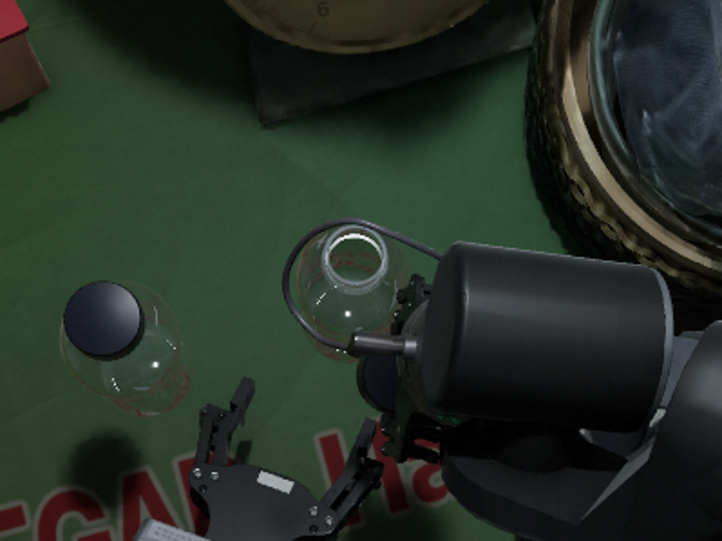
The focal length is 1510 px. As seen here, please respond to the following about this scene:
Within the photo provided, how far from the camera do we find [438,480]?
0.987 m

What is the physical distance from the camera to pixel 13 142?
1023mm

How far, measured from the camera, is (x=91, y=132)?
1.026 meters

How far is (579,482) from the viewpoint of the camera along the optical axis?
521 mm

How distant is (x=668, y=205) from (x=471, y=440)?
0.390 m

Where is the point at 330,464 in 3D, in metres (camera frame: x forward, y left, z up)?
(0.987, 0.020, -0.127)

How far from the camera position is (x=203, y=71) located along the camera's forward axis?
3.399ft

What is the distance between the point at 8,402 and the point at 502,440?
21.49 inches

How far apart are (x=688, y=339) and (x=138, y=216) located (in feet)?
1.598

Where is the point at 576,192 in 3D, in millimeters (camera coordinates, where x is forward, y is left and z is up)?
(937, -134, 48)

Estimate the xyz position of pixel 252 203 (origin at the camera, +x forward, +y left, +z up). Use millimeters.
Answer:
(1019, 72, 45)

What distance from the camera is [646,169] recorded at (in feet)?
2.887

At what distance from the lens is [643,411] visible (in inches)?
19.87

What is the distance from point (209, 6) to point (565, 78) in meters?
0.274

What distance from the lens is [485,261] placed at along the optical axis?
0.499 meters

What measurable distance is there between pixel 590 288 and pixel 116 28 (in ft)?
2.020

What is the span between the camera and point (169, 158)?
3.359ft

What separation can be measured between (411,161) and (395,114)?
3.5cm
